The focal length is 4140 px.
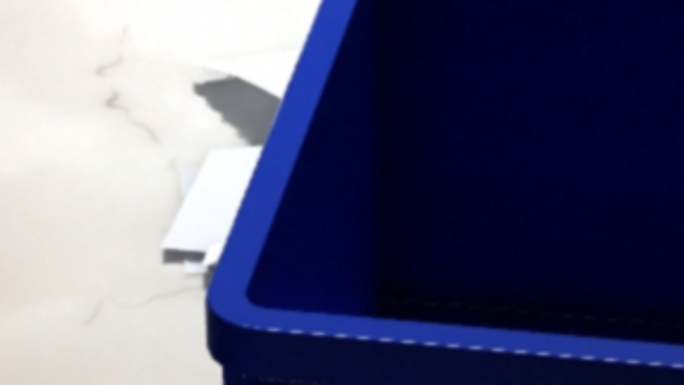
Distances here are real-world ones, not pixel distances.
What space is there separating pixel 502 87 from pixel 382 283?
0.146m

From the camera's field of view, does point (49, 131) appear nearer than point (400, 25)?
No

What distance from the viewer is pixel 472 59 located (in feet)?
7.404

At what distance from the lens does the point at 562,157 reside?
2278 mm

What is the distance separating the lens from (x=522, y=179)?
90.17 inches

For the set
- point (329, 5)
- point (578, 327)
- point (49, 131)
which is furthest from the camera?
point (49, 131)

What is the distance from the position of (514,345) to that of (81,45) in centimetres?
78.1

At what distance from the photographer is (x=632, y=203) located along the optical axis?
2285 millimetres

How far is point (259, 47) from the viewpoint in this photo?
2614mm

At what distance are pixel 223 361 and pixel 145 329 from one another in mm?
409

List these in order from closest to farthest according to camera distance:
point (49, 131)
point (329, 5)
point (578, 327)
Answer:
1. point (329, 5)
2. point (578, 327)
3. point (49, 131)

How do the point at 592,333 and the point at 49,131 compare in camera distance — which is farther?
the point at 49,131

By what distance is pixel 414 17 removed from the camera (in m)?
2.250

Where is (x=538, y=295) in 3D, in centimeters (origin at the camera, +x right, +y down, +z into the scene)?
(11.0, 5.8, 232.7)

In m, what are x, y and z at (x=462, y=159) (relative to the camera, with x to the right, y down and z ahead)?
(0.067, -0.018, 2.291)

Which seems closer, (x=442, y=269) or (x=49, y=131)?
(x=442, y=269)

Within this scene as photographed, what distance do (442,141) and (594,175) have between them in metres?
0.086

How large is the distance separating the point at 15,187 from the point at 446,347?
2.058ft

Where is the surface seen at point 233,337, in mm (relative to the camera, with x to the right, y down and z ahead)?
(-50, 67, 1919)

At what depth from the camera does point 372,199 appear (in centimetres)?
228.7

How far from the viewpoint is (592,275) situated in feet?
7.592

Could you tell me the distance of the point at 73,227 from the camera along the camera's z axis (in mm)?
2431

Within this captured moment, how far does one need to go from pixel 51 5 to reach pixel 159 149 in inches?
7.88
